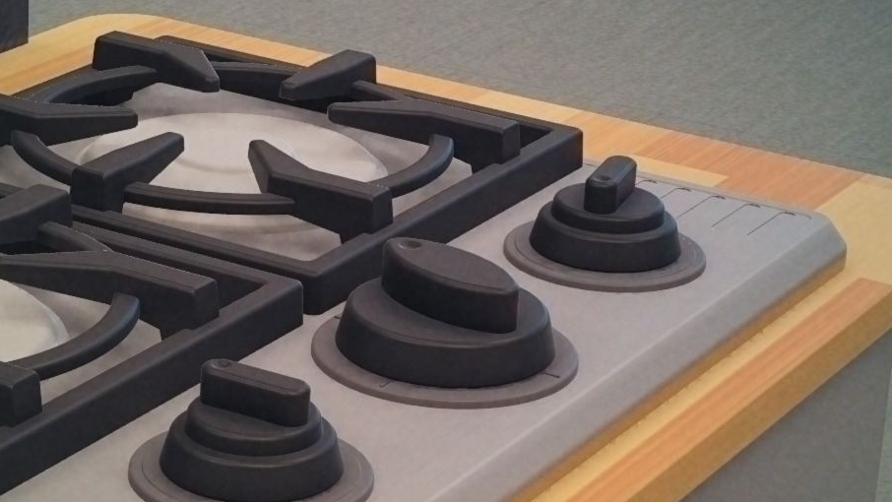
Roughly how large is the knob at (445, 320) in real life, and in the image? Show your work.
Real span ≈ 4.7 cm
Endpoints: (354, 290), (555, 357)
Span in the image = √((555 − 354)² + (357 − 290)²) = 212 px
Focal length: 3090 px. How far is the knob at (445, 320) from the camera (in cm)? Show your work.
Depth = focal length × real span / span in the image = 3090 × 4.7 / 212 = 68.5 cm
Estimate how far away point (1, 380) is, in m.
0.601
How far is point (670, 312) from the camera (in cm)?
70.7
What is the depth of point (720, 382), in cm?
70.0
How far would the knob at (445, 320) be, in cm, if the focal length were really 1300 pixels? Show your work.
Depth = focal length × real span / span in the image = 1300 × 4.7 / 212 = 28.8 cm
